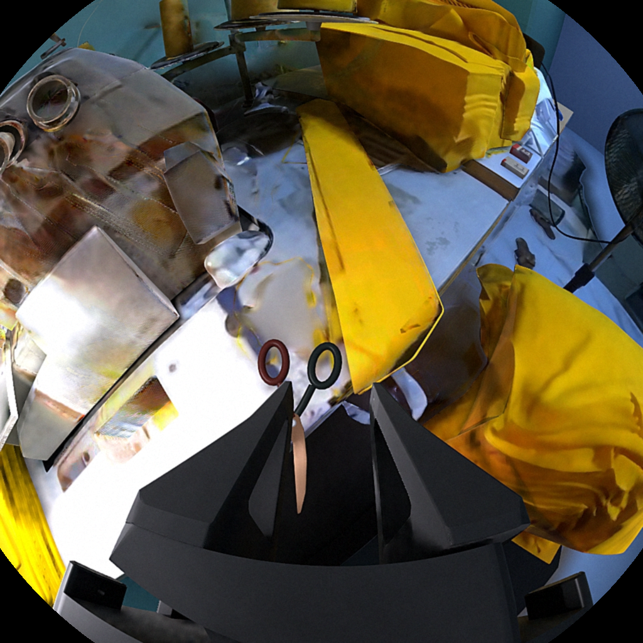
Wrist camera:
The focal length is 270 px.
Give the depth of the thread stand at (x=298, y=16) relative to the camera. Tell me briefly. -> About 113 mm.
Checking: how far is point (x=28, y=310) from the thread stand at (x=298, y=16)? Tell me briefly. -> Somewhere around 276 mm.
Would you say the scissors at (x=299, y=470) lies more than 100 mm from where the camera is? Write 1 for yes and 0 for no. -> 1
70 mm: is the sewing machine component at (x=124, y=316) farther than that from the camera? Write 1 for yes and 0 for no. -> 1
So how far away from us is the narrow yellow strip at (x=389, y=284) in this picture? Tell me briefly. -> Roughly 182 mm.
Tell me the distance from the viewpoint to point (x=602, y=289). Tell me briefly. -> The camera is 961 mm from point (x=602, y=289).
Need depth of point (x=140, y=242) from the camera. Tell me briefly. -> About 141 mm from the camera.
